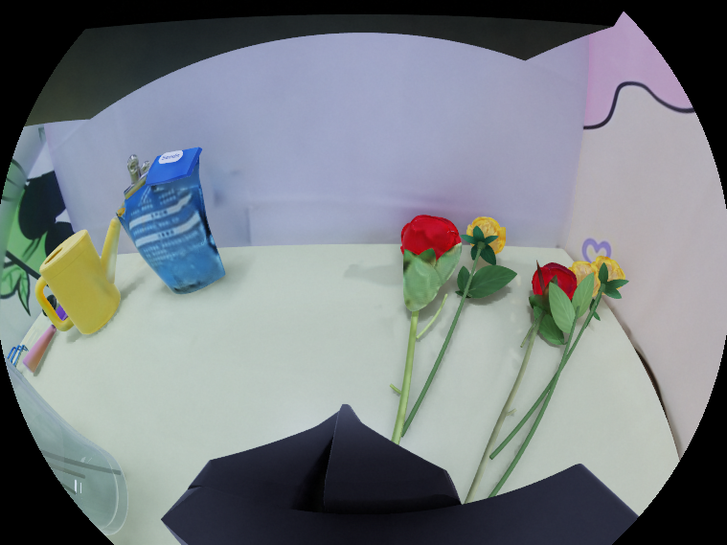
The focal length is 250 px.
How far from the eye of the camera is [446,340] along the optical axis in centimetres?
19.1

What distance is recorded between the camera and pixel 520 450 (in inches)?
4.46

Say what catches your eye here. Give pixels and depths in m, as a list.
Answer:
- metal bulldog clip (132, 165): 0.186 m
- red rose (562, 275): 0.204 m
- blue bag (157, 233): 0.215 m
- yellow rose (482, 236): 0.257 m
- yellow watering can (76, 269): 0.164 m

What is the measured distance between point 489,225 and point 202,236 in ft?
1.08

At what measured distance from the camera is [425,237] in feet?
0.83

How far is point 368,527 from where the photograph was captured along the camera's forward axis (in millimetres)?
22

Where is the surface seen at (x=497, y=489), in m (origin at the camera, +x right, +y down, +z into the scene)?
(0.080, 0.130, 0.097)

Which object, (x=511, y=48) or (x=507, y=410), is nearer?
(x=511, y=48)

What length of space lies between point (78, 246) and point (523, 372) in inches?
19.25

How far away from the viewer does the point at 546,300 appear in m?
0.20

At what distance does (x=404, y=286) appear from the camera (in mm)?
237

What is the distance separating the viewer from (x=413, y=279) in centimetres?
24.0

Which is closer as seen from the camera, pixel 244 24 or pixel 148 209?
pixel 244 24

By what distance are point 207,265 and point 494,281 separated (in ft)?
1.06

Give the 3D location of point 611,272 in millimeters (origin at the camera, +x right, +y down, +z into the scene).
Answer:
(285, 0, 193)

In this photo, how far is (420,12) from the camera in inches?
0.43

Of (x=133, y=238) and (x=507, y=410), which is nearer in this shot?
(x=507, y=410)

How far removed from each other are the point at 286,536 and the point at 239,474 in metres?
0.01
